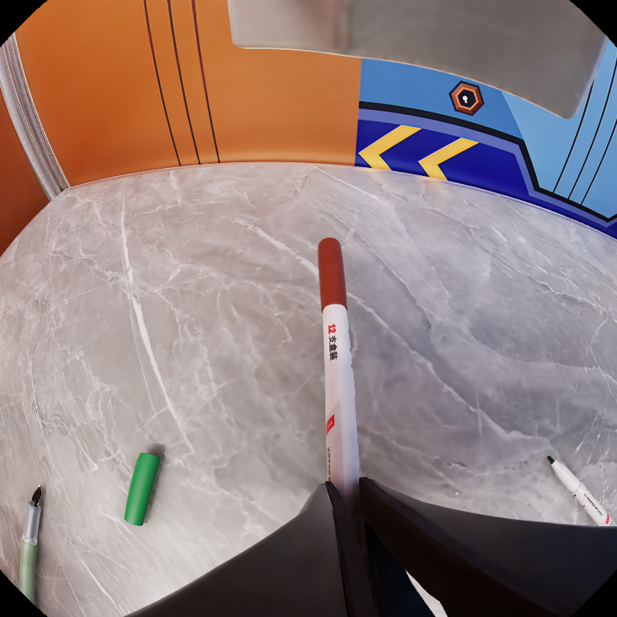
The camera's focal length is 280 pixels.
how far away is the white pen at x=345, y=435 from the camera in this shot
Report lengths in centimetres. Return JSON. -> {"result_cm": 7.8}
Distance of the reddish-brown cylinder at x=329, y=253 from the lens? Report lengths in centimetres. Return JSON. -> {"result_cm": 12.7}
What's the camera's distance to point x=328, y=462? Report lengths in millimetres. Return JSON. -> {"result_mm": 75}
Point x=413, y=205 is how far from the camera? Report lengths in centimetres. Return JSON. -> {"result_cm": 26.1}
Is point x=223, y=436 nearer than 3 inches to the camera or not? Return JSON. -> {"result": false}
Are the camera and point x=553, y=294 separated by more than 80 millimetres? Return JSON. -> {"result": true}
